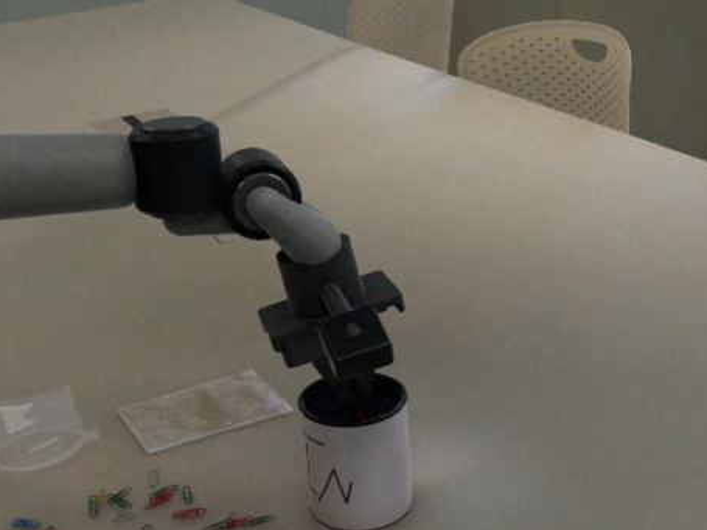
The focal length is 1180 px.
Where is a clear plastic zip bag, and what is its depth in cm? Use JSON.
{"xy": [250, 390], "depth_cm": 113.9}
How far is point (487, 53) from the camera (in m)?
2.19
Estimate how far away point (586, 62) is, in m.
2.11
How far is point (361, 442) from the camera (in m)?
0.88
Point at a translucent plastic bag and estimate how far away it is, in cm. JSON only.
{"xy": [19, 421], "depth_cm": 108.0}
